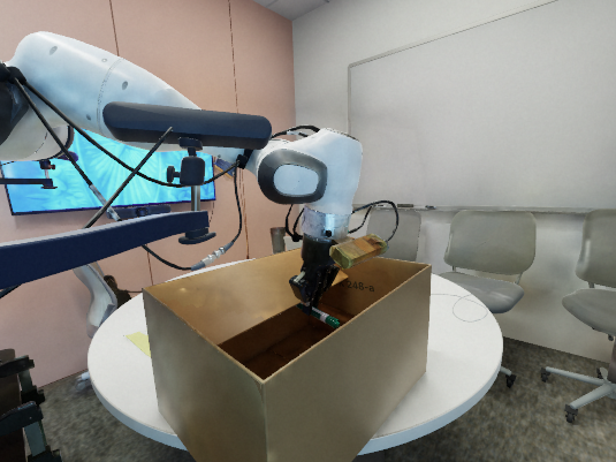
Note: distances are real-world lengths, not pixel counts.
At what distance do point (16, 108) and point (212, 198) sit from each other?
2056 mm

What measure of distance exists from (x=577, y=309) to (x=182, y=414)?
5.579 feet

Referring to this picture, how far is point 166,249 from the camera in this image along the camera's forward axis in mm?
2167

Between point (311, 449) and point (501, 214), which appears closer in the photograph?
point (311, 449)

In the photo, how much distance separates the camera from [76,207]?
1687 mm

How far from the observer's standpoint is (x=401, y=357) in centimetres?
53.4

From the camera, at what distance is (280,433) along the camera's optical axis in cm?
29.4

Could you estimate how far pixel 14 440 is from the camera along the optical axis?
1.471ft

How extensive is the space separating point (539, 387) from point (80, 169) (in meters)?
2.222

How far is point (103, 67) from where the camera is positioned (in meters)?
0.359

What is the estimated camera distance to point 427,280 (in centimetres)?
60.0

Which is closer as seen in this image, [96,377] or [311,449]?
[311,449]

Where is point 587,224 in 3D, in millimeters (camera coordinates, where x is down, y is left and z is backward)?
(-31, -1503, -1565)

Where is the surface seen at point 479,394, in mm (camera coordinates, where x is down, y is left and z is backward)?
(352, -366, -600)

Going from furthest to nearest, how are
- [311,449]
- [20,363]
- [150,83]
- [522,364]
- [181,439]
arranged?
[522,364], [20,363], [181,439], [150,83], [311,449]

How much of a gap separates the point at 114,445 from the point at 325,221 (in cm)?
158.7

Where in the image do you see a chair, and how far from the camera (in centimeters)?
[471, 241], 189.1 centimeters

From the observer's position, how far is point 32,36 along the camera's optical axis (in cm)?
34.7
